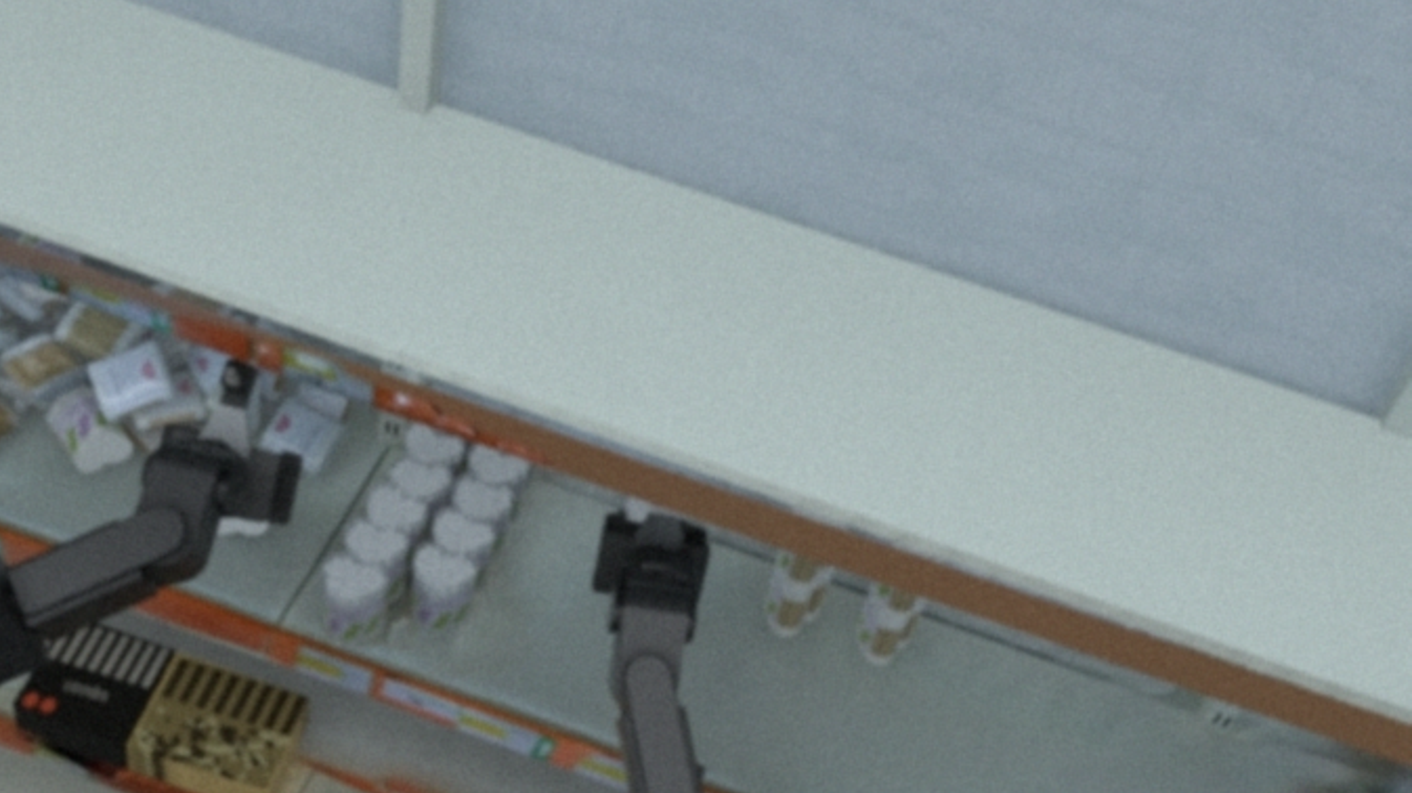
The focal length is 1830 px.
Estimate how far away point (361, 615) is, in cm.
176.0
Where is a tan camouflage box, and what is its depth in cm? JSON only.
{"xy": [189, 735], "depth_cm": 207.0}
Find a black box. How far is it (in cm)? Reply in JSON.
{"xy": [114, 695], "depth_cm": 209.2}
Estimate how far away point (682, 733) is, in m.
1.580
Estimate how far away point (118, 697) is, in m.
2.091
